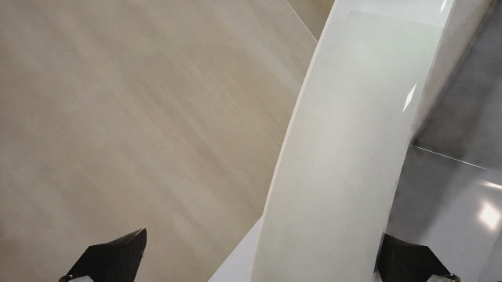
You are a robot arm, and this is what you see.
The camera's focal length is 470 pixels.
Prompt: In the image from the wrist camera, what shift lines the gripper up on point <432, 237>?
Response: Roughly 8.1 inches to the right and 5.3 inches down.

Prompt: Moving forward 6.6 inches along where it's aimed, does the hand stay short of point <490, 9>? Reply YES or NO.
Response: YES

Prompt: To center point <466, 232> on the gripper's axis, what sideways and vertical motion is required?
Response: 9.5 inches to the right and 5.0 inches down, roughly.

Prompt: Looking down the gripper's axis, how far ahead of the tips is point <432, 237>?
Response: 12.1 inches forward.

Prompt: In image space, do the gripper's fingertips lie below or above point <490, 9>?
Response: The gripper's fingertips appear below point <490, 9> in the photo.

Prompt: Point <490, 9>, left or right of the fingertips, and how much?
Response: 9.2 inches to the right, roughly.

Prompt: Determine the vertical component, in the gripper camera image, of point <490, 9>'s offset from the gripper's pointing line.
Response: Nudge it 4.5 inches up.

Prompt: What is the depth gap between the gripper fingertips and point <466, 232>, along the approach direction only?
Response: 12.0 inches forward.

